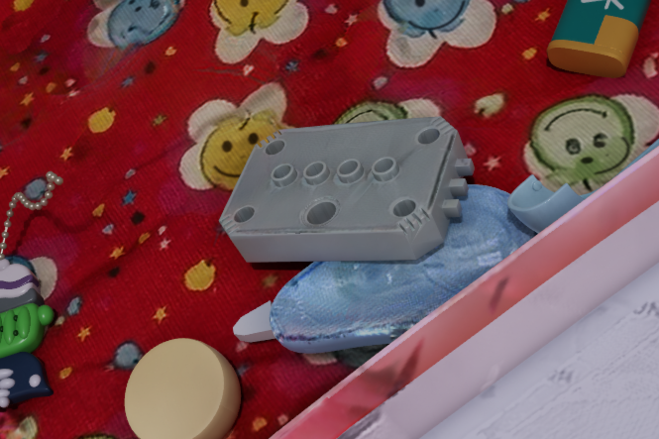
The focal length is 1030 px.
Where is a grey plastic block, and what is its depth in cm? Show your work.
Pixel: (273, 207)
Edges: (228, 201), (467, 185)
Apparent size = √((467 − 228)² + (201 − 185)²) = 240 px
Real size ≈ 6.7 cm
Distance = focal length × real size ÷ apparent size = 1030 × 6.7 ÷ 240 = 28.8 cm
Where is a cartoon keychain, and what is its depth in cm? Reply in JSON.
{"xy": [19, 316], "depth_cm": 30.1}
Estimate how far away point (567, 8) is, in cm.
29.0
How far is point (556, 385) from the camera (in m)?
0.25
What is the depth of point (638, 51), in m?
0.29
